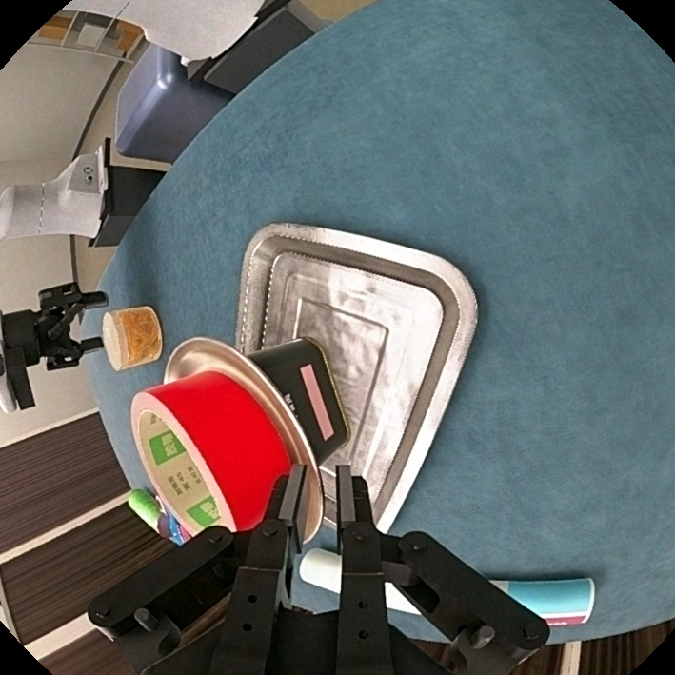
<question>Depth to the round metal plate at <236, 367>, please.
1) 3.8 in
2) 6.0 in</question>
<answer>2</answer>
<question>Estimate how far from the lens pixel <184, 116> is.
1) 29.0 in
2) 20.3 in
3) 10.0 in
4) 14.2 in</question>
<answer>4</answer>
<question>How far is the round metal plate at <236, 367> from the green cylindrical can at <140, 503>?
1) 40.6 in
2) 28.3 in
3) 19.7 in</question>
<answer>2</answer>
